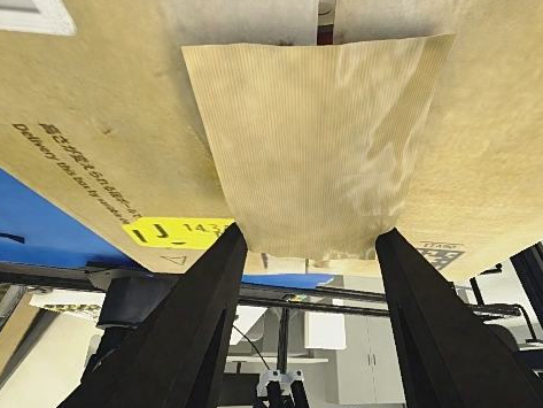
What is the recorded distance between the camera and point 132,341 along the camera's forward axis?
6.9cm

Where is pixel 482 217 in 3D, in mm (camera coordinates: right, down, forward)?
(84, 5, 100)

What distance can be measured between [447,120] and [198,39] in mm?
60

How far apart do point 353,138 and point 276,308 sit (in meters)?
0.743

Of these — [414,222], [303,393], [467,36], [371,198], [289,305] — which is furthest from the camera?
[289,305]

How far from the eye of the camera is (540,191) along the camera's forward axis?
0.080 metres

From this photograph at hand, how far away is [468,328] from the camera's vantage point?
61mm

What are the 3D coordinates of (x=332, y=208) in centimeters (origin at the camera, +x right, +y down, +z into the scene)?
(1.8, 0.1, 7.5)

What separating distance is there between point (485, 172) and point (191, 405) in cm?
10.6

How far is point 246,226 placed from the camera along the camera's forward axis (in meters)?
0.090

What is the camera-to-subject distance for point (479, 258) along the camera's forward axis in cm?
13.2

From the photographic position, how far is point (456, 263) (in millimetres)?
142

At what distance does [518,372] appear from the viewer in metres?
0.052

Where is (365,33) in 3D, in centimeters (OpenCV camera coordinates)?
(1.8, -3.3, 4.7)

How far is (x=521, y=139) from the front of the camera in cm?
6.3

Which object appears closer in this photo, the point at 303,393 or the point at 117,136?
the point at 117,136

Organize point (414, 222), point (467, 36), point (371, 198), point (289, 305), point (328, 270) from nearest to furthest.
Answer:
point (467, 36), point (371, 198), point (414, 222), point (328, 270), point (289, 305)

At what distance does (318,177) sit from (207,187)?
0.051 metres

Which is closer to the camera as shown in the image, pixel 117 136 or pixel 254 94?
pixel 254 94

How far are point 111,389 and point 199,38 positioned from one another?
0.236 feet

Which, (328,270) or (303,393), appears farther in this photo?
(303,393)

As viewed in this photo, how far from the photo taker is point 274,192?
0.239 feet

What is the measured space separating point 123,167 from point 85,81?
1.32 inches
